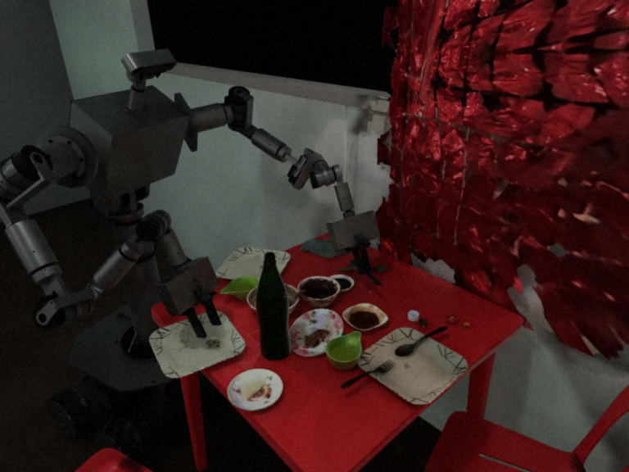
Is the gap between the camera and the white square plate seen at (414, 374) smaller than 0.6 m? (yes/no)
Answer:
No.
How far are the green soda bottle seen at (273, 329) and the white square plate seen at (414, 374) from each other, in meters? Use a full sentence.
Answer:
The actual distance between the green soda bottle seen at (273, 329) and the white square plate seen at (414, 374) is close to 0.351 m.
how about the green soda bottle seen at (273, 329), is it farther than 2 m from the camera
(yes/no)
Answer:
No.
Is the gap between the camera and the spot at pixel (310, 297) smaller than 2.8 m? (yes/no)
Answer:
Yes.
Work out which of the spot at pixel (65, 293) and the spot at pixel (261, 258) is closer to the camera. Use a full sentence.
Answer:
When the spot at pixel (65, 293) and the spot at pixel (261, 258) are compared by distance to the camera, the closer is the spot at pixel (65, 293).
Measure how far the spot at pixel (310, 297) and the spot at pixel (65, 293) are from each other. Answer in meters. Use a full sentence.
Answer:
Measured point to point, the spot at pixel (310, 297) and the spot at pixel (65, 293) are 0.643 m apart.
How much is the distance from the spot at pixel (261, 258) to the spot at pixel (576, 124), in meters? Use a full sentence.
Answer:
Measured point to point, the spot at pixel (261, 258) and the spot at pixel (576, 124) are 1.010 m apart.
